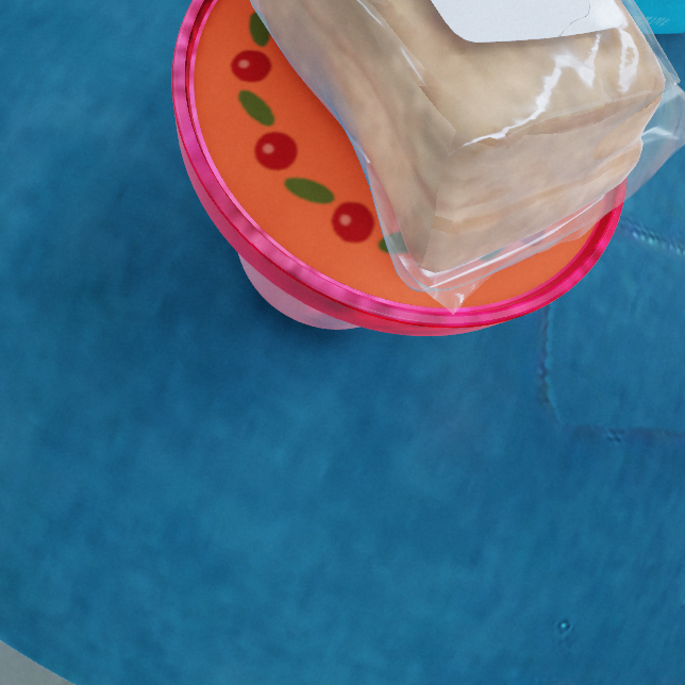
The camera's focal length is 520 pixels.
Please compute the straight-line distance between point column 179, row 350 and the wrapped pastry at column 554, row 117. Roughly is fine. Roughly 0.17 m.
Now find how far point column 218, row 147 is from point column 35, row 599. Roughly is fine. Roughly 0.20 m.
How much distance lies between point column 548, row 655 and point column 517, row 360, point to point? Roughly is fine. Roughly 0.16 m.
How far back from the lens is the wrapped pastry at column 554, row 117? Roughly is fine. Roughly 0.07 m.
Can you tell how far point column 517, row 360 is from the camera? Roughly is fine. Roughly 0.24 m.
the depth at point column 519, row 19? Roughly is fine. Roughly 0.07 m.
